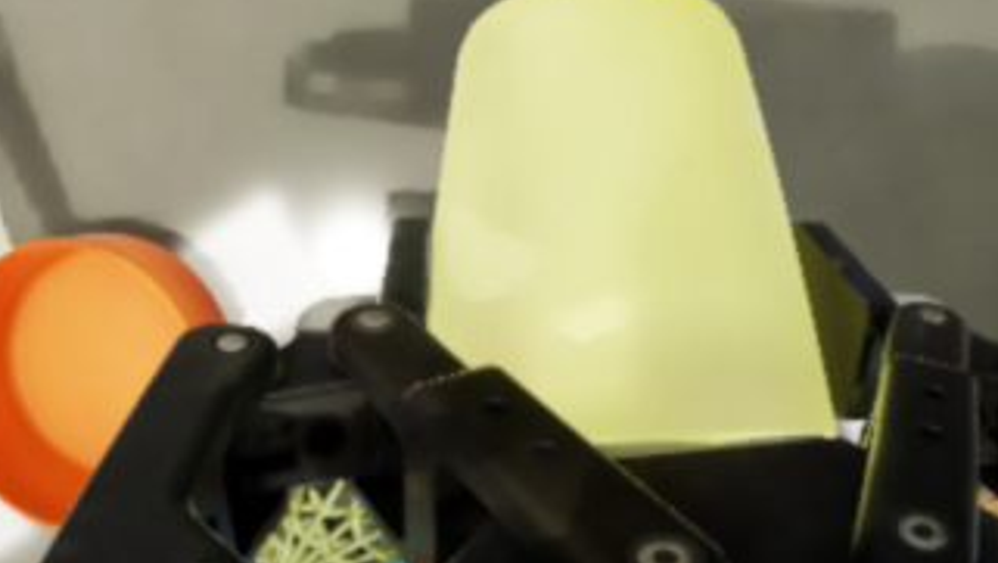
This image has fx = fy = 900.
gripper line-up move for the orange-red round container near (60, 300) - left 16.2 cm, down 5.6 cm
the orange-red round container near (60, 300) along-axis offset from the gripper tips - 9.6 cm
